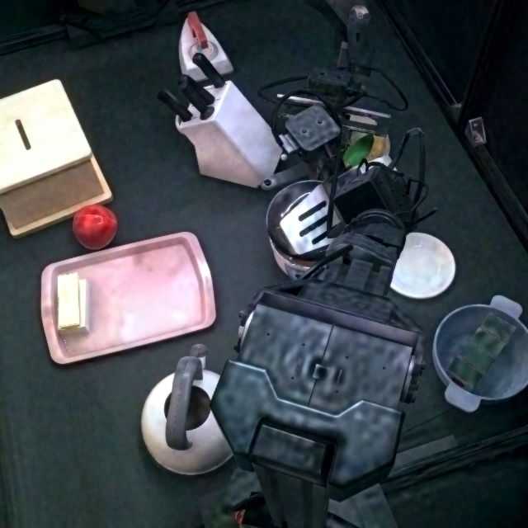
Could a parallel gripper set to 0.9 in close around the red ball like fruit at (92, 231)? No.
